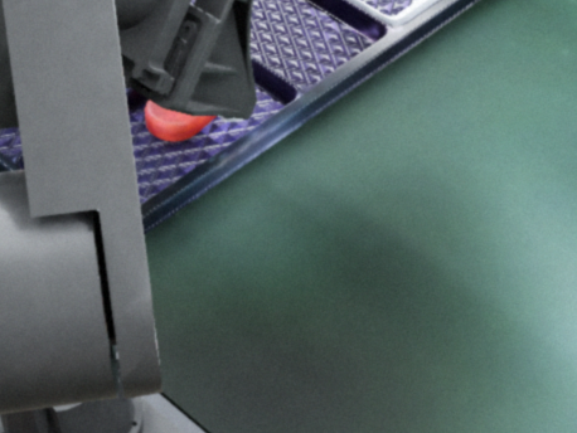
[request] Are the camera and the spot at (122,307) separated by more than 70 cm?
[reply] No.
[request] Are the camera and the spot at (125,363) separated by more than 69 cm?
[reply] No.
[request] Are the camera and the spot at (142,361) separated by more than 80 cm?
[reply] No.
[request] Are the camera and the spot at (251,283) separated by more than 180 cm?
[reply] No.
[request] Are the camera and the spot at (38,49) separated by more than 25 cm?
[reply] Yes.
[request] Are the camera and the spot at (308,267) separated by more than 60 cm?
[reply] Yes.
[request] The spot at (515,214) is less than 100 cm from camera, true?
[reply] Yes.
